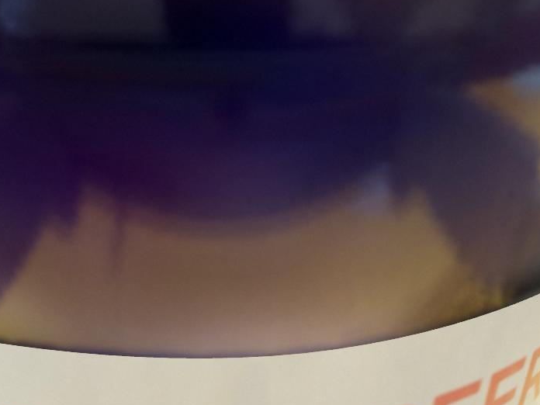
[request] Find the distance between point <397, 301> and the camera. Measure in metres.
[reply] The camera is 0.04 metres from point <397, 301>.
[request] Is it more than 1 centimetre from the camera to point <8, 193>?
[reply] yep
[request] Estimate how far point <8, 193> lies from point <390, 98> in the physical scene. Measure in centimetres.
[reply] Roughly 2 centimetres in a straight line.
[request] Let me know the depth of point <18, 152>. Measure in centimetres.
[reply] Approximately 3 centimetres.
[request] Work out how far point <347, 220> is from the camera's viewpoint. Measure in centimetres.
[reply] That's 3 centimetres.
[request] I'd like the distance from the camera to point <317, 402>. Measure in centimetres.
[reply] It's roughly 4 centimetres from the lens.
